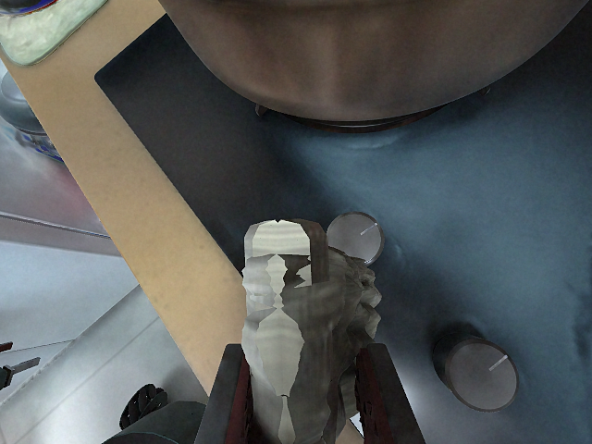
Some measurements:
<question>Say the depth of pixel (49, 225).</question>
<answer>Its depth is about 0.730 m.</answer>
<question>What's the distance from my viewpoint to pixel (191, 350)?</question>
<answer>It's 0.239 m away.</answer>
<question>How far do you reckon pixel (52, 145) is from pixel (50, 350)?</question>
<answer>I'd say 0.712 m.</answer>
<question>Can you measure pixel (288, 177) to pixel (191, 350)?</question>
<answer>Just about 0.165 m.</answer>
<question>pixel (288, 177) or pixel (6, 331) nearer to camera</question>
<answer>Going with pixel (288, 177).</answer>
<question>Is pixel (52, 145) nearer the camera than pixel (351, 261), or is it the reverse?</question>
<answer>Pixel (351, 261), by the look of it.</answer>
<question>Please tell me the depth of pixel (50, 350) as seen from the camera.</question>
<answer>Depth: 1.030 m.</answer>
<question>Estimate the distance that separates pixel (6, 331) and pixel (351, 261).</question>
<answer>I get 1.115 m.</answer>
